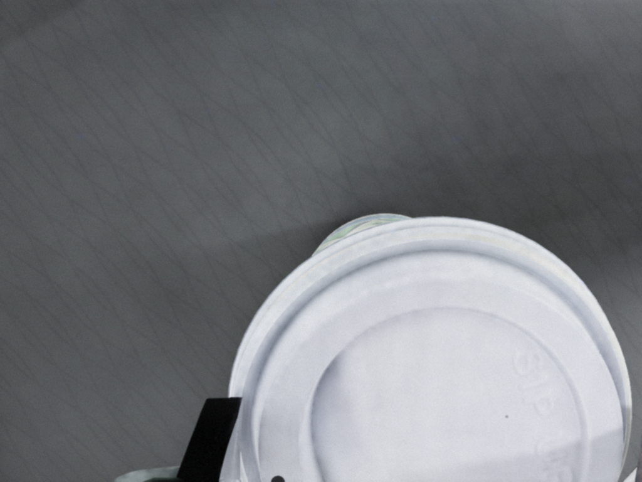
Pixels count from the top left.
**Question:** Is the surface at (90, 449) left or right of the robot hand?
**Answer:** left

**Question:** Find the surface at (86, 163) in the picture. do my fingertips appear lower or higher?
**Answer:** lower

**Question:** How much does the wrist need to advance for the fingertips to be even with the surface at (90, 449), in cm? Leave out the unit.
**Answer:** 10.8

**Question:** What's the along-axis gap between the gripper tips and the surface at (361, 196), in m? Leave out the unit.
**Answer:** 0.107

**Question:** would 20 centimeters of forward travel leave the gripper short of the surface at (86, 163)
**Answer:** nope

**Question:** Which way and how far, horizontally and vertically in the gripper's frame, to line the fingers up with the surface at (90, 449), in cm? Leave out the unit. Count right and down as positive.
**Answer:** (-11.3, 6.1)

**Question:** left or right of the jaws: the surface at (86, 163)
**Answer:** left

